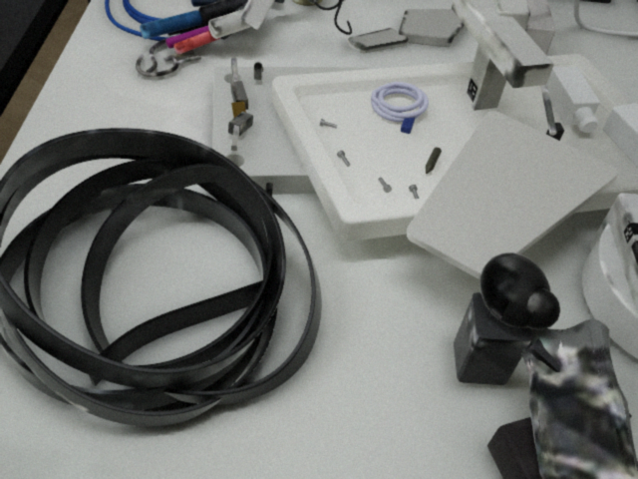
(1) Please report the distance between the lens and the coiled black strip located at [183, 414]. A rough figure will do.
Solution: approximately 0.46 meters
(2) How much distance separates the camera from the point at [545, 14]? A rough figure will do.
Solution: approximately 0.75 meters
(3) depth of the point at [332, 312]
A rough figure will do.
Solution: approximately 0.54 meters
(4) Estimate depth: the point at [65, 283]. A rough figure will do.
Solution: approximately 0.54 meters
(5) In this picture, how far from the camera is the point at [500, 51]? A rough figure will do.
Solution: approximately 0.59 meters
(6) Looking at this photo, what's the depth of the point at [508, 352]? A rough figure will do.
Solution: approximately 0.47 meters
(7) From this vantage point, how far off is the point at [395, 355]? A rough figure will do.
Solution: approximately 0.52 meters
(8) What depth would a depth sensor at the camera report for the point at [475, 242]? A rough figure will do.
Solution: approximately 0.52 meters
